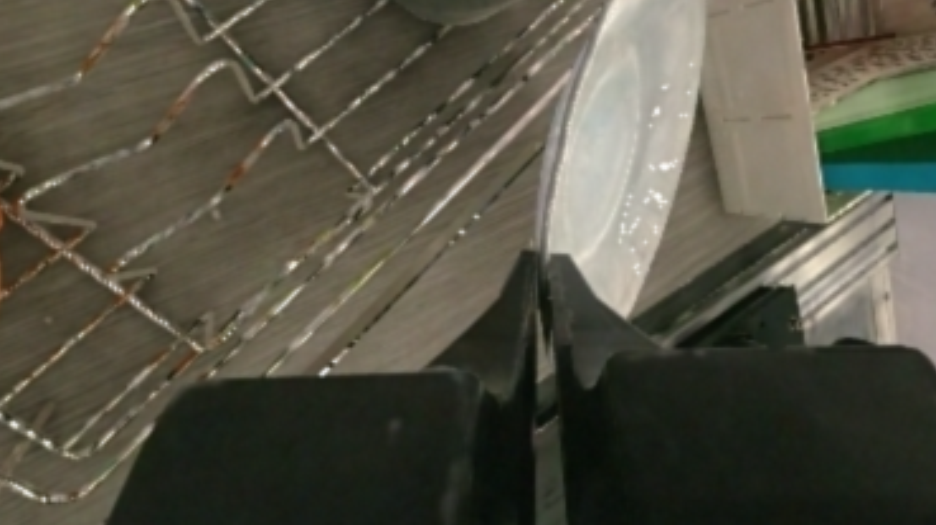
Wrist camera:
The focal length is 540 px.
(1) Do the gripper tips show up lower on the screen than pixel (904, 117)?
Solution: Yes.
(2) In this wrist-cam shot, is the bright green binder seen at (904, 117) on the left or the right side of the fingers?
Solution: Right.
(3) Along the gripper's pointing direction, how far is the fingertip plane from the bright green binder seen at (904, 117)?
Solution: Something like 0.162 m.
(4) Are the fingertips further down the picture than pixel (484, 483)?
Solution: No.
